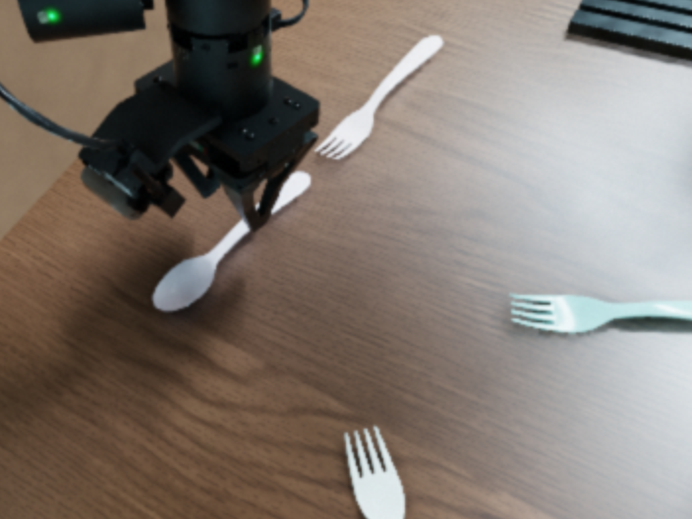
### The plastic spoon at <189, 278> is how far from the camera? Tell me briefly.
About 49.8 cm.

### Could you figure out which of point <329, 447> and the plastic fork at <350, 128> is farther away? Tell me briefly.
My answer is the plastic fork at <350, 128>.

### Looking at this photo, what's the depth of point <248, 217>? Tell me briefly.
Roughly 45.3 cm from the viewpoint.

